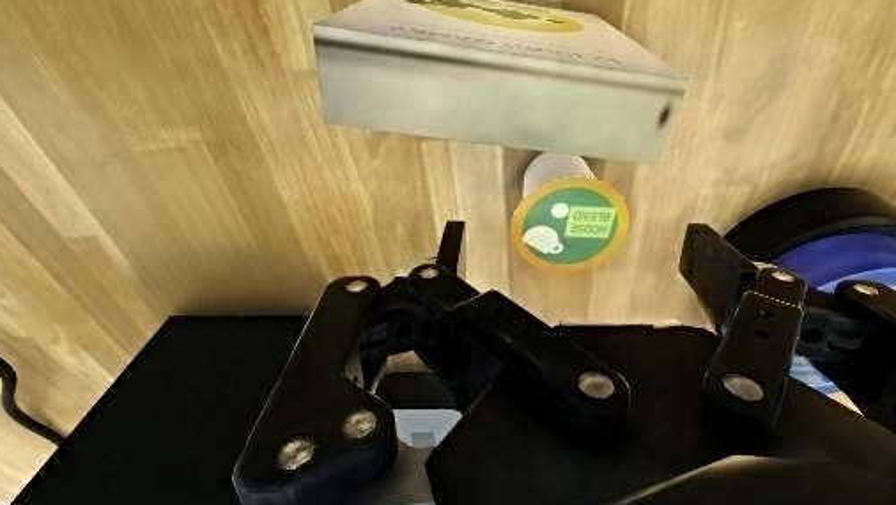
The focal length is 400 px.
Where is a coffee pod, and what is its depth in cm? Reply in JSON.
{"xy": [572, 231], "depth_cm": 17.7}
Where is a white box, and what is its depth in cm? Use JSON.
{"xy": [523, 61], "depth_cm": 8.6}
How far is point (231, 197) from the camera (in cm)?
21.7
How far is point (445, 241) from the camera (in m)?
0.14
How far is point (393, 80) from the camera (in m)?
0.09
